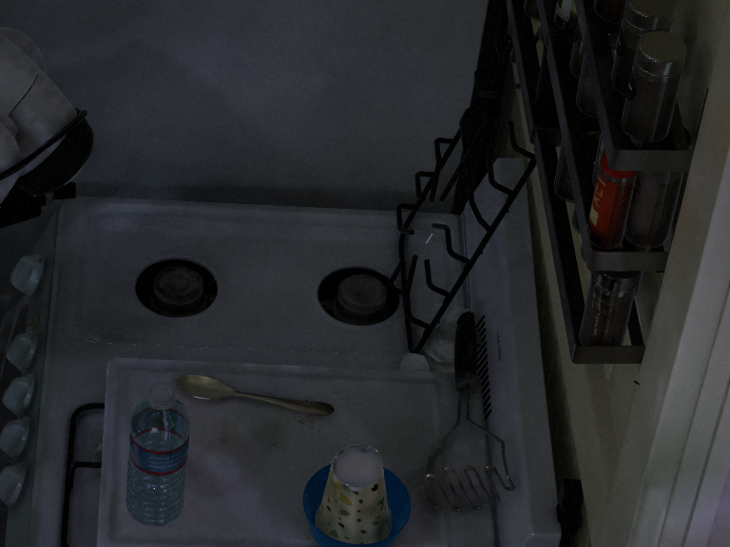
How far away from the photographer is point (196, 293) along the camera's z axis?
296.7cm

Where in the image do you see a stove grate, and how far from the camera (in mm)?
(72, 426), 2780 mm

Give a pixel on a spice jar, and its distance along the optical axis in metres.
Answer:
(649, 84), 2.067 metres

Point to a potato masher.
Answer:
(463, 333)

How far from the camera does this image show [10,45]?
2498 millimetres

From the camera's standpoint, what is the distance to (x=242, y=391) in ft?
9.150

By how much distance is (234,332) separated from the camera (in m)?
2.946

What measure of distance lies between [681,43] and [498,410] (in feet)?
2.654

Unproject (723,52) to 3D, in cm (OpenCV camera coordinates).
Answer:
(29.5, -18.2, 197.3)

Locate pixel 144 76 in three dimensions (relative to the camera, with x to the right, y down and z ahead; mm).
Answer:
(-272, -244, 2968)

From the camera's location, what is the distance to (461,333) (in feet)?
9.407

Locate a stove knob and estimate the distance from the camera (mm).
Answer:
[31,269], 3009 mm

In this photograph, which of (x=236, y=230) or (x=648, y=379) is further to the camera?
(x=236, y=230)

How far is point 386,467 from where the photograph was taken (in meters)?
2.730

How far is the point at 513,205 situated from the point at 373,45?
0.263m

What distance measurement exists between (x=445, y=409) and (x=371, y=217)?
1.211ft

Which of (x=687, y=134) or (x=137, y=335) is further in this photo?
(x=137, y=335)

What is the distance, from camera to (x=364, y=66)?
2.979m

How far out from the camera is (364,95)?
3013 millimetres

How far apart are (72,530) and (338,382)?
0.358m

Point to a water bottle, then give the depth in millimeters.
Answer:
[163, 452], 2538 millimeters

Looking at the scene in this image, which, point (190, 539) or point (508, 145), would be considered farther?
point (508, 145)
